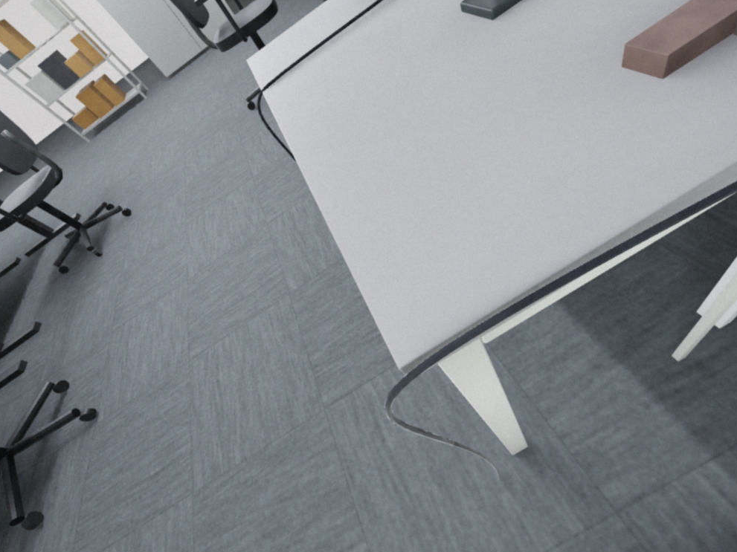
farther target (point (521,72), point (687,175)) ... point (521,72)
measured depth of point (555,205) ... 22.9cm
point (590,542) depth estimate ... 61.8cm
